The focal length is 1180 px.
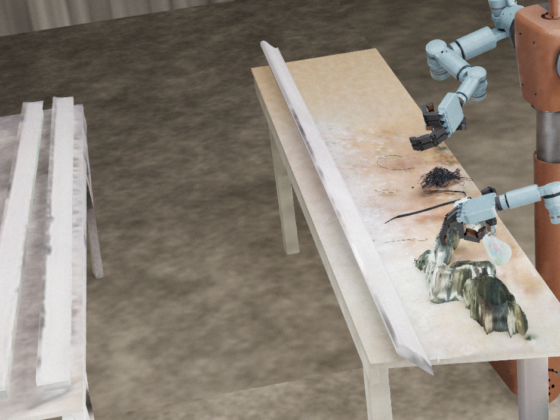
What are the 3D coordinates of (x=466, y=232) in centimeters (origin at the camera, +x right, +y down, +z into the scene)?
(52.9, 6.3, 333.7)

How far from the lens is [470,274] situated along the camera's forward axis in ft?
11.096

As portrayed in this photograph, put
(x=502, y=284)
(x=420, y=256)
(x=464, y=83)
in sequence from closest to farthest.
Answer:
1. (x=502, y=284)
2. (x=420, y=256)
3. (x=464, y=83)

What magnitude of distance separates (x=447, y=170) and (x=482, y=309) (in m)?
0.965

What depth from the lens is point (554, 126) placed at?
3.886m

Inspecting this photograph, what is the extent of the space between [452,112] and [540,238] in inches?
24.01

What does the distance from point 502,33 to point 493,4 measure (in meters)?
0.110

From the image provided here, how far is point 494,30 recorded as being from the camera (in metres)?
4.200

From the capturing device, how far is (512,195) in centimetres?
327.6

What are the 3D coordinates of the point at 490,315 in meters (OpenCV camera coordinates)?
(0.577, 0.291, 3.227)

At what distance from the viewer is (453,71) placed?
13.241 feet

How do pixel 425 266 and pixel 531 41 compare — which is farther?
pixel 531 41

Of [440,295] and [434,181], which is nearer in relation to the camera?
[440,295]

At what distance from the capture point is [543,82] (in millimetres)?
3761

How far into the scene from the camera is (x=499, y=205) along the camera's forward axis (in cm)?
329.1

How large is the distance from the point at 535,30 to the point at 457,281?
89.7 centimetres

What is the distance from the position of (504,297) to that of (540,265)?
36.04 inches

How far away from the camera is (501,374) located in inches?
166.73

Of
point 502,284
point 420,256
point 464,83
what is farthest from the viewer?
point 464,83

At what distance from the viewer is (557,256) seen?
4.095 metres

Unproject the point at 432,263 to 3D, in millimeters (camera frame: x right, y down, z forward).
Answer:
(452, 158, 3484)

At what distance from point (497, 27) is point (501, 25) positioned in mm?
25
